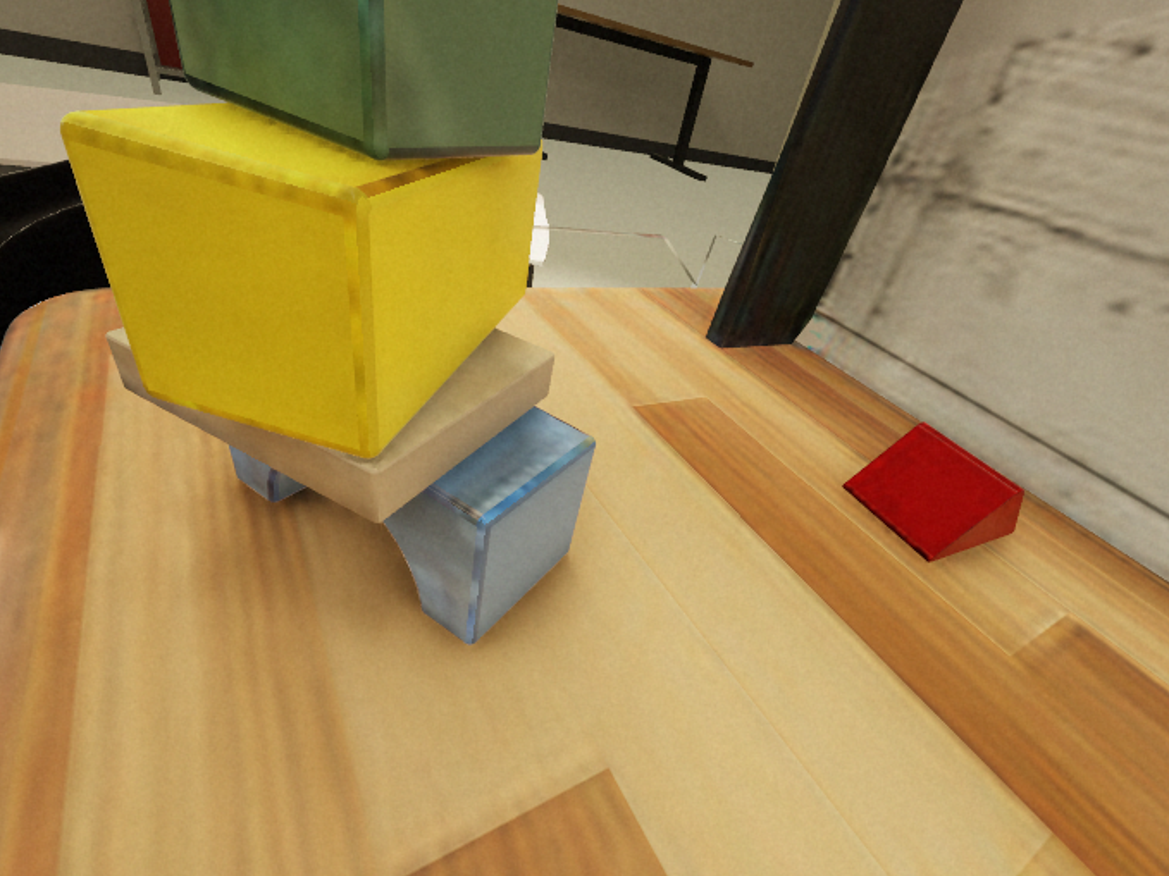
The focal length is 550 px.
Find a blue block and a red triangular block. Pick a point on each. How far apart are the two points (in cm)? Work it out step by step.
Blue block: pixel (510, 530), depth ≈ 8.1 cm
Red triangular block: pixel (944, 486), depth ≈ 13.9 cm
Difference across the image ≈ 10.0 cm
Depth difference = 13.9 - 8.1 = 5.8 cm
Total distance = sqrt(difference across the image^2 + depth difference^2) = sqrt(10.0^2 + 5.8^2) = 11.6 cm
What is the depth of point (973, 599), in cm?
12.8
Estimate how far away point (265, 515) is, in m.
0.103
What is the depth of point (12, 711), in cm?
7.0
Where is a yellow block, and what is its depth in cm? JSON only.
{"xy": [262, 291], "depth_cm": 5.3}
